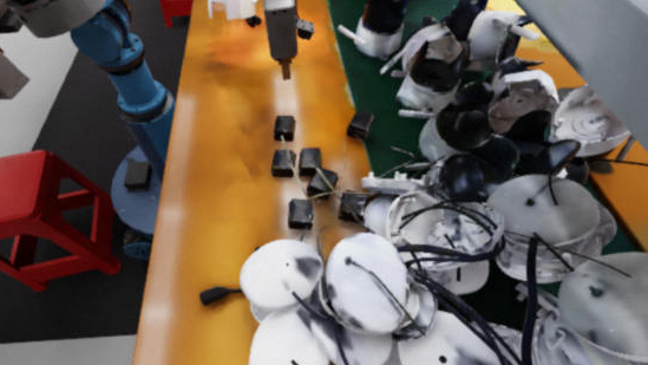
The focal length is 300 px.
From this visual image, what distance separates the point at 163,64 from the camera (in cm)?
194.0

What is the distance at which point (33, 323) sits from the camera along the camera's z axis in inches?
39.99

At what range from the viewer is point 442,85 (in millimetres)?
711

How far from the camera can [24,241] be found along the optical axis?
1049 mm

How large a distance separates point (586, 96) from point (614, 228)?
315mm

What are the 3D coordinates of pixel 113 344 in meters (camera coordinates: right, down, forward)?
(-0.804, 0.617, 1.017)

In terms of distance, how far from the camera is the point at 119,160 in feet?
4.867

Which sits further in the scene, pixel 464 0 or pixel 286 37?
pixel 464 0

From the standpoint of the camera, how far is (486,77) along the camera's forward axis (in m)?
0.824

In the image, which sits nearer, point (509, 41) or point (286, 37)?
point (286, 37)

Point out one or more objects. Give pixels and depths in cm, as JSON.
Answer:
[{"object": "flat white cover", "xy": [268, 268], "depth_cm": 43.4}, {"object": "white housing", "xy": [499, 32], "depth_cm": 73.0}, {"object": "white oval cover", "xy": [361, 311], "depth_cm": 36.0}]

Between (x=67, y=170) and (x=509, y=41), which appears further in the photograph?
(x=67, y=170)

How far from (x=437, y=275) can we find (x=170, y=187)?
1.676 ft

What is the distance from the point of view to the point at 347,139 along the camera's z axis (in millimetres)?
684

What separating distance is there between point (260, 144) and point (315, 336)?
0.409 meters

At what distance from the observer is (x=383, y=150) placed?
691 mm

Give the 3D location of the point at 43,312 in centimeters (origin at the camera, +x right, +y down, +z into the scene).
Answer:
(-113.9, 52.5, 104.1)

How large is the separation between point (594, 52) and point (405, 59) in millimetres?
623
